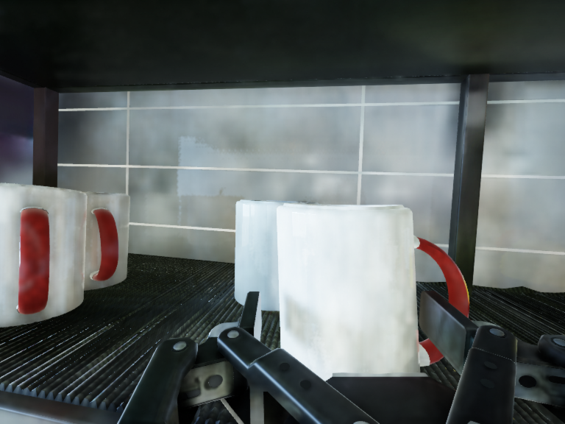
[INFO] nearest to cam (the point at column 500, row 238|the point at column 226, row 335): The point at column 226, row 335.
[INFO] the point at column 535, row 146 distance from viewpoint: 15 inches.
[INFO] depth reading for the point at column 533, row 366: 4 inches.
